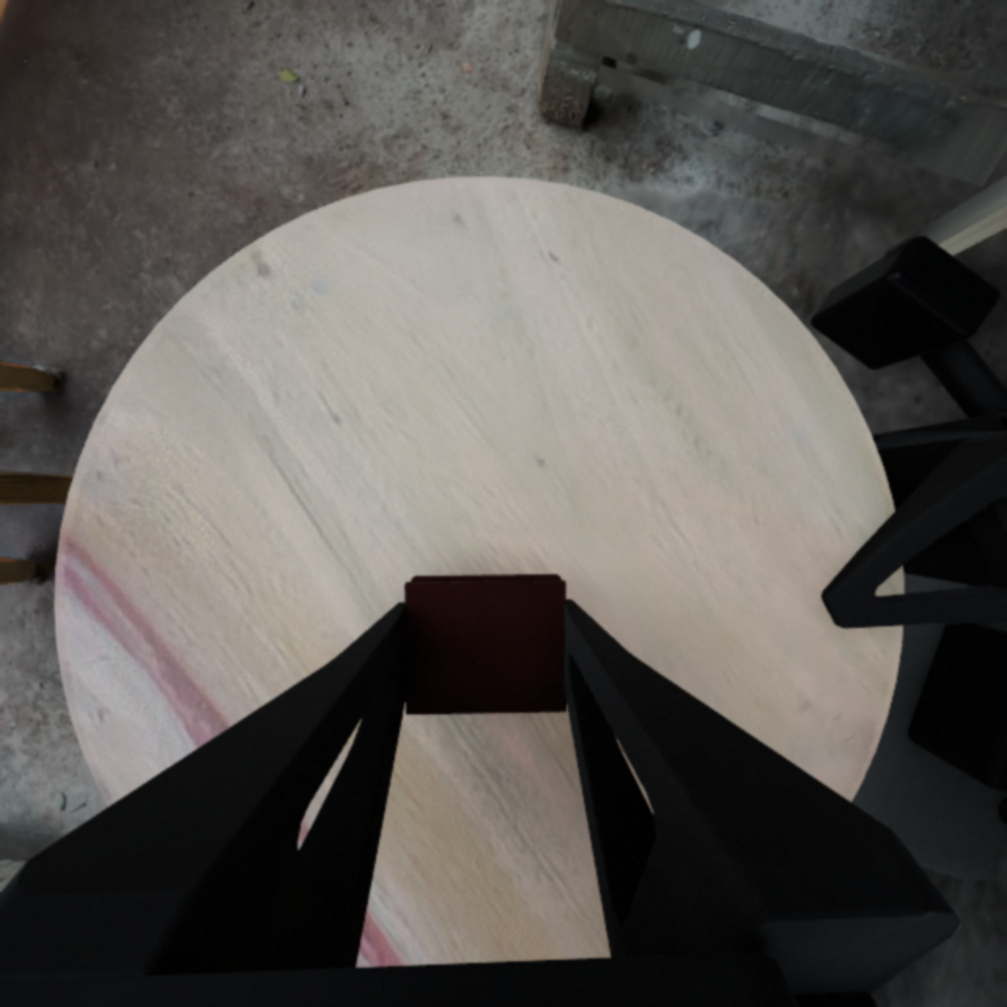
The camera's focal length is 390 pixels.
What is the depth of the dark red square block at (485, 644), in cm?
10.6
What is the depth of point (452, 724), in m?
0.14
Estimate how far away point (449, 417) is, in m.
0.14
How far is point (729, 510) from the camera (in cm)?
14.3
